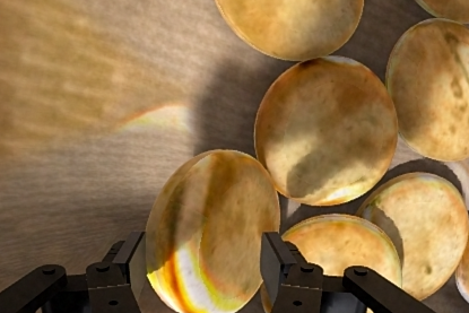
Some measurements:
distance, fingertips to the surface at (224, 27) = 0.125 m
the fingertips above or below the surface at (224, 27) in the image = below
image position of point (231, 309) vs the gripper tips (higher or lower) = lower
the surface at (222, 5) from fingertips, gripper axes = right: 0.009 m / up: 0.123 m / forward: 0.029 m
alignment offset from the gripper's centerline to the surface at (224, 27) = right: 0.012 m / up: 0.115 m
